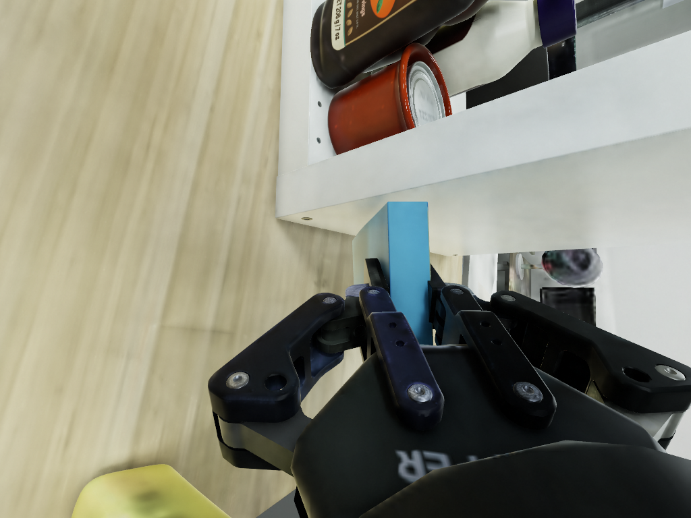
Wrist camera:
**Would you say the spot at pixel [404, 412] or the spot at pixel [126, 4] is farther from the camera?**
spot at pixel [126, 4]

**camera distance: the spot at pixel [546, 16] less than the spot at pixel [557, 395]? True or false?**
false

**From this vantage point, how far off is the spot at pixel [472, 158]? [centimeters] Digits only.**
16.1

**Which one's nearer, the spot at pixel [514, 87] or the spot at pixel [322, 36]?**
spot at pixel [322, 36]

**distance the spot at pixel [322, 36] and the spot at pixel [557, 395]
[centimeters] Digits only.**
27.6

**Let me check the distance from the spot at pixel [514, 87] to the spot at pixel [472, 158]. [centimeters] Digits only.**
79.6

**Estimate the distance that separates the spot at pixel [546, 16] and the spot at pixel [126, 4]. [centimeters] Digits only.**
28.8

